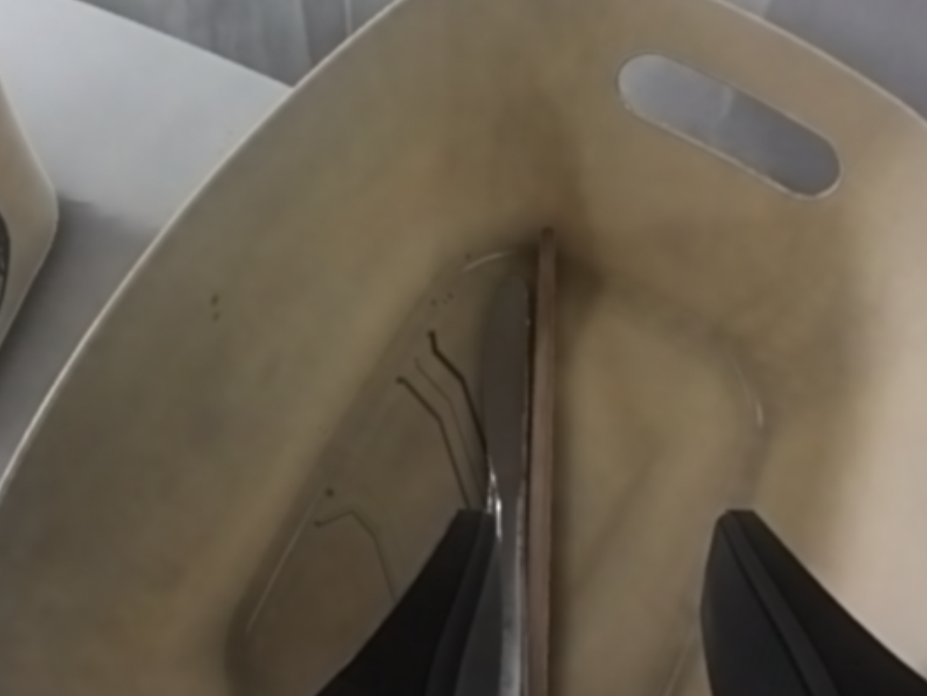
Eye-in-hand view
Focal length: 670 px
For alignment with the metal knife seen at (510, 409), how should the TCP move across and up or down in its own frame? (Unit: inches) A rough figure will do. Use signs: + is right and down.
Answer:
(-1, 2)
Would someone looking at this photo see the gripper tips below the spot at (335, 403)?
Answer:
yes
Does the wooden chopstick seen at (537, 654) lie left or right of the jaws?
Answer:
left
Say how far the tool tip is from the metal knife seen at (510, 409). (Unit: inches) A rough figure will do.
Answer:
6
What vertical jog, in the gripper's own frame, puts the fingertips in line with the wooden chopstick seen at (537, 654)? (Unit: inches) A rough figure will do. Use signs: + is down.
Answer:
4
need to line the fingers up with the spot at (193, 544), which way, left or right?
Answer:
left
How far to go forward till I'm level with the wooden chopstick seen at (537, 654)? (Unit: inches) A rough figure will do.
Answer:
3
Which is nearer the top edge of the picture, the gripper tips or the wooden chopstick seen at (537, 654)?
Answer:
the gripper tips
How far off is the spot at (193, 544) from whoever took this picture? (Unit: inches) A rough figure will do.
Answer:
6
